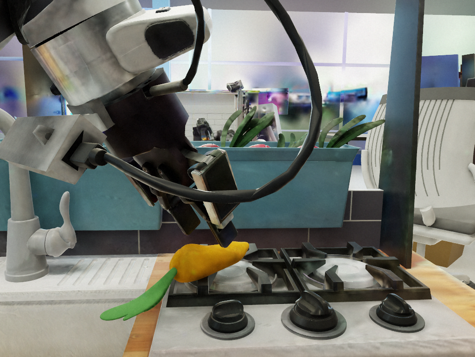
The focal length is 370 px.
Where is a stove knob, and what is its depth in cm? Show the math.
Position in the image: (219, 319)
Opposite edges: (207, 320), (245, 314)
Apparent size = √((245 - 207)² + (320 - 314)²) = 38 px
True size ≈ 3.5 cm
Distance = focal length × true size / apparent size = 370 × 3.5 / 38 = 34.1 cm
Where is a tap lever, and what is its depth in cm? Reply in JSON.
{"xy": [54, 248], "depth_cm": 45.7}
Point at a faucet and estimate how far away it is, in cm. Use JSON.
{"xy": [21, 208], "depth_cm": 45.2}
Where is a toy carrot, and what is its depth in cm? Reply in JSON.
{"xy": [188, 268], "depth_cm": 36.4}
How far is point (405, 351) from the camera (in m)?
0.312
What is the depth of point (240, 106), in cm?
205.2
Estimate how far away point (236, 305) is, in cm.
33.4
